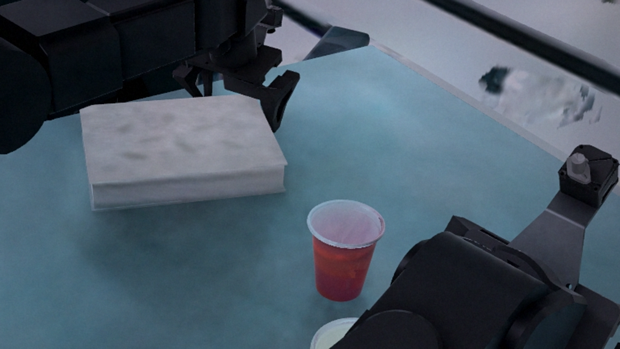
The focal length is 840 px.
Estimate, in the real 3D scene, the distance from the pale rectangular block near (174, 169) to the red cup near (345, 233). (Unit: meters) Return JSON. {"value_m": 0.213}
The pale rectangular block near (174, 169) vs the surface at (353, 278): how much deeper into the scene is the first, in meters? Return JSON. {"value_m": 0.124}
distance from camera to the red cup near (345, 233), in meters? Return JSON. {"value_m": 0.845}
